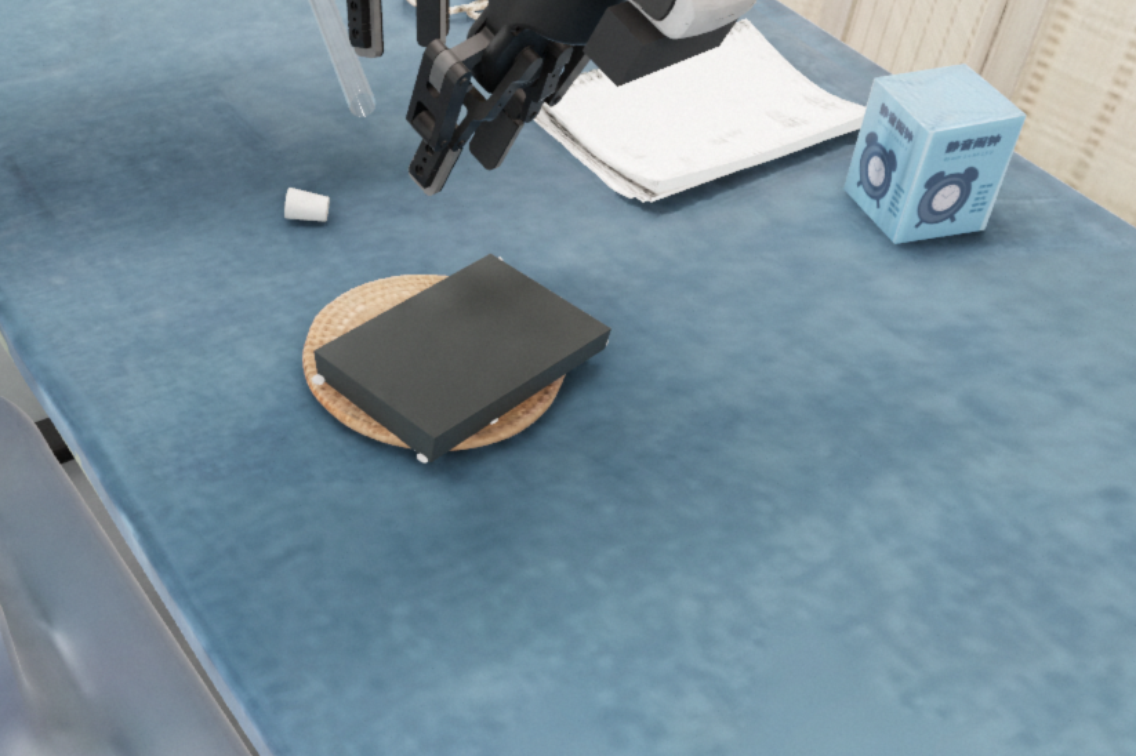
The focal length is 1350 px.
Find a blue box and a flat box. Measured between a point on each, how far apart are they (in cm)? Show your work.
Blue box: pixel (960, 137), depth ≈ 85.5 cm
Flat box: pixel (479, 316), depth ≈ 79.5 cm
Gap across the image ≈ 33.1 cm
Depth gap = 85.5 - 79.5 = 6.0 cm
Distance = √(gap across the image² + depth gap²) = √(33.1² + 6.0²) = 33.6 cm
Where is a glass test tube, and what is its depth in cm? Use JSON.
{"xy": [337, 48], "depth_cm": 101.4}
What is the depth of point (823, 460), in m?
0.767
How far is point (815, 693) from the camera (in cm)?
65.8
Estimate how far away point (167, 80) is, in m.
1.010
